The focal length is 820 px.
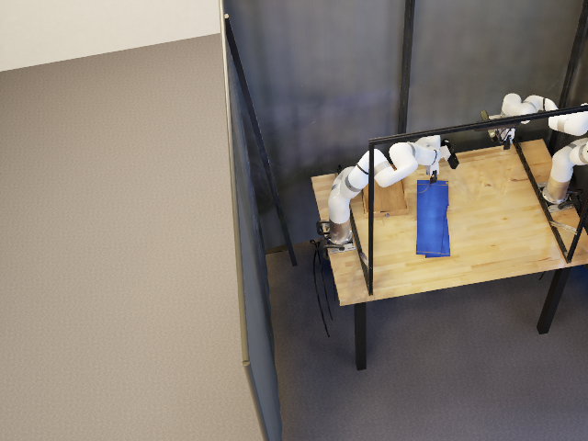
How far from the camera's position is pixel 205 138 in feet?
18.25

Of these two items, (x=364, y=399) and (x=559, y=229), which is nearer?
(x=559, y=229)

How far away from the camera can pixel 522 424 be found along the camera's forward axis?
13.855ft

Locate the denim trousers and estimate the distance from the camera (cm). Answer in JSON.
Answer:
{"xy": [436, 227], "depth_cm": 400.3}

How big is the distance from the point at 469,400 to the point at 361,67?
5.957ft

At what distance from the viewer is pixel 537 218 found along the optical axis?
13.140 feet

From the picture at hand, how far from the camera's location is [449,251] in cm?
392.1

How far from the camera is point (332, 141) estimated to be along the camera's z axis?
4342 mm

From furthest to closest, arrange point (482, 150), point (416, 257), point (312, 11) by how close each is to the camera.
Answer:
point (482, 150) > point (416, 257) > point (312, 11)

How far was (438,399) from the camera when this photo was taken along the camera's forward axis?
4335mm

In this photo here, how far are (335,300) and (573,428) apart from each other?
143.2 centimetres

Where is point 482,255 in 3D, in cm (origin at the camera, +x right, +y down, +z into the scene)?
(89.3, 16.7, 389.8)

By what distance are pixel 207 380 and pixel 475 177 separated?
1.80 m

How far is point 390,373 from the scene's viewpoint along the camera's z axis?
444.2cm

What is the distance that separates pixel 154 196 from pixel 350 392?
6.048 ft

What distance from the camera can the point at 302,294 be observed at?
15.673 feet

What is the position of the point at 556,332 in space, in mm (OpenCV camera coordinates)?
(1438, 612, 4519)

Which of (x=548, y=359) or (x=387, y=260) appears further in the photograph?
(x=548, y=359)
